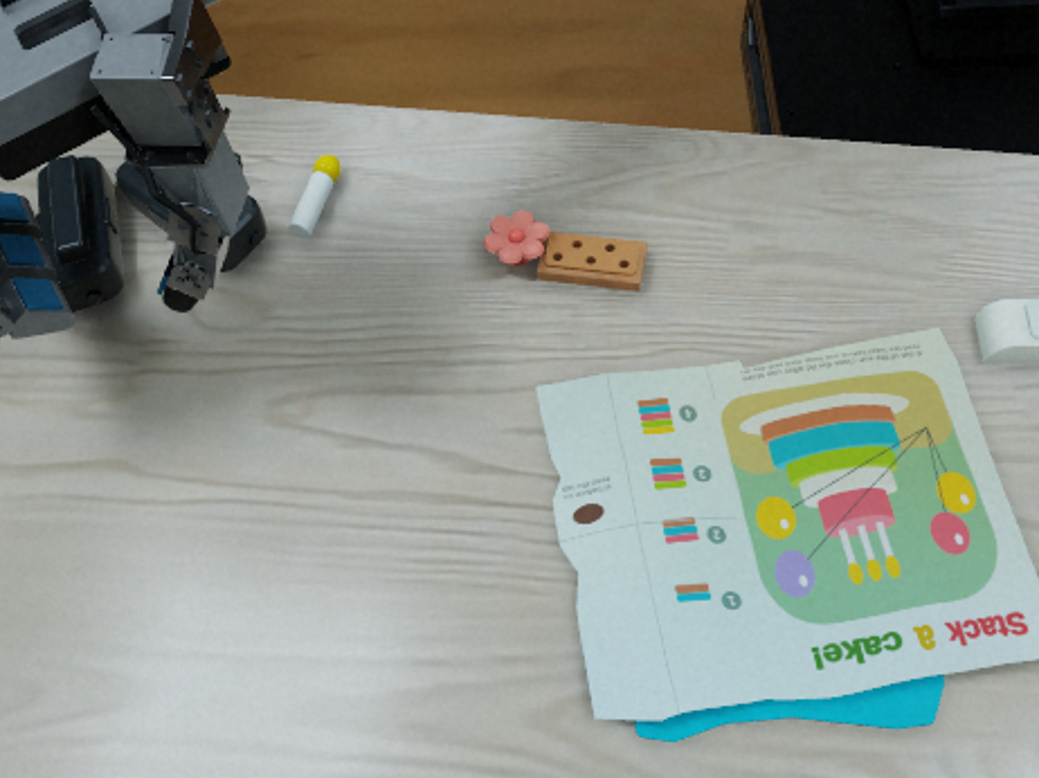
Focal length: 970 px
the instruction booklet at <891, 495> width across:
9in
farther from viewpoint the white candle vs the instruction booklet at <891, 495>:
The white candle
